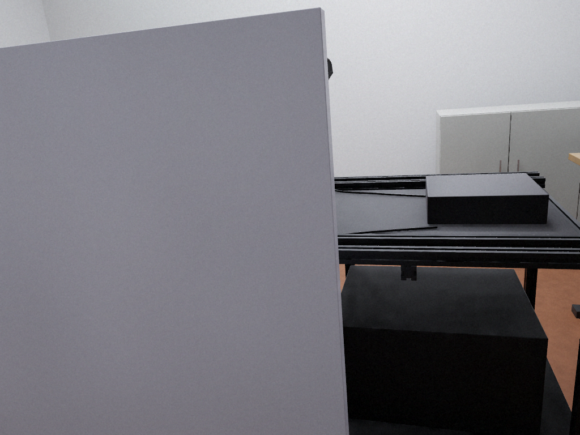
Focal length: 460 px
Question: Give me the depth of the spot at (558, 355).
a. 333.0cm b. 181.1cm
Answer: b. 181.1cm

Question: What distance is there between the spot at (161, 431) and the spot at (558, 355)?
a. 166.3cm b. 503.3cm c. 289.3cm d. 875.8cm
Answer: a. 166.3cm

Question: Could you estimate how far the spot at (118, 357) is from the camera?
a. 37.0cm b. 74.8cm
Answer: b. 74.8cm

Question: The spot at (347, 372) to the spot at (354, 335), how far?
a. 32.3cm b. 54.1cm c. 19.2cm d. 11.5cm
Answer: d. 11.5cm

Question: How far away from the viewer does the spot at (137, 273) sit?
a. 68.9cm b. 225.8cm c. 38.1cm d. 124.8cm
Answer: a. 68.9cm

Question: Distance to the spot at (354, 335) exceeds distance to the spot at (161, 431) by how much?
a. 80.9cm b. 176.3cm c. 37.1cm
Answer: c. 37.1cm

Question: Work out whether the spot at (179, 432) or the spot at (347, 372) is the more distant one.
a. the spot at (347, 372) b. the spot at (179, 432)
Answer: a. the spot at (347, 372)

Question: Kindly provide the distance between the spot at (137, 273) and the spot at (118, 357).
a. 16.4cm b. 33.9cm
Answer: a. 16.4cm

